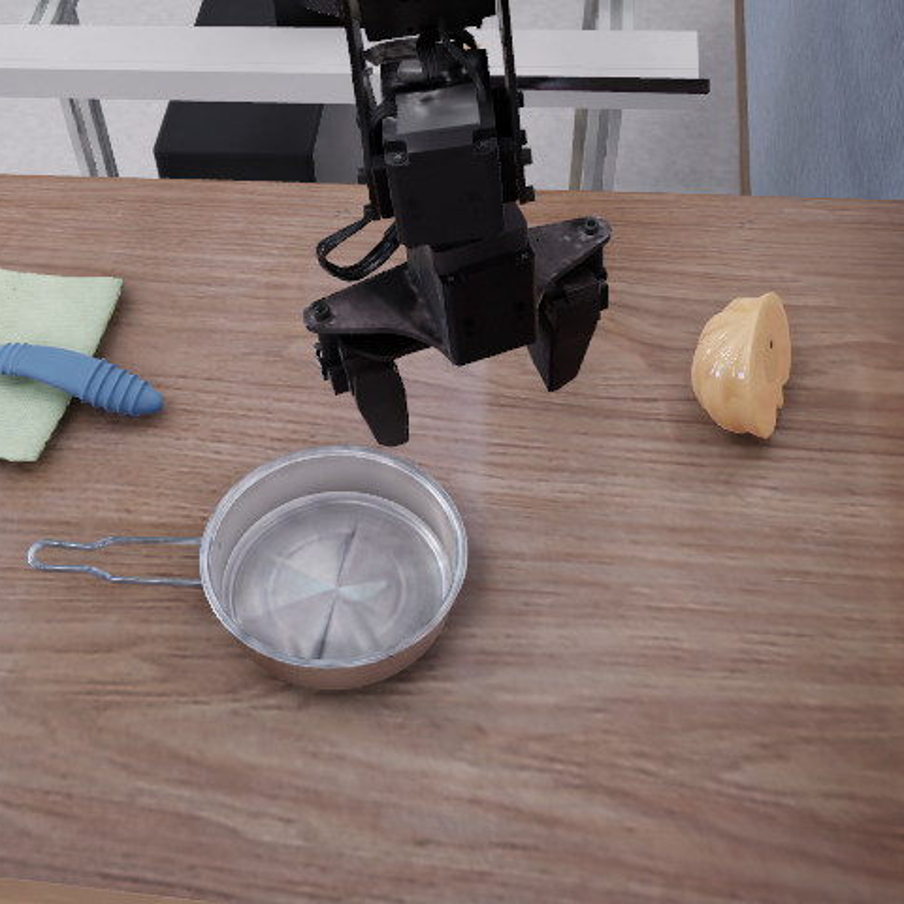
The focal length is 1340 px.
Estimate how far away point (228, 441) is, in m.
0.57
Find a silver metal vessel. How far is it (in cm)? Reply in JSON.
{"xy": [356, 548], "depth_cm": 53.0}
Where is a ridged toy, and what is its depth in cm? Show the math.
Location: (733, 341)
Edge pixels: (728, 428), (754, 297)
Size in pixels = √((754 − 728)² + (428 − 297)²) = 134 px
True size ≈ 5.3 cm
Depth = focal length × true size / size in pixels = 1340 × 5.3 / 134 = 53.0 cm
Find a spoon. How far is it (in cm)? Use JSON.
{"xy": [108, 388], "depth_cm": 57.5}
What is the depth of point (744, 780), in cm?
45.6
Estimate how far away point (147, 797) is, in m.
0.47
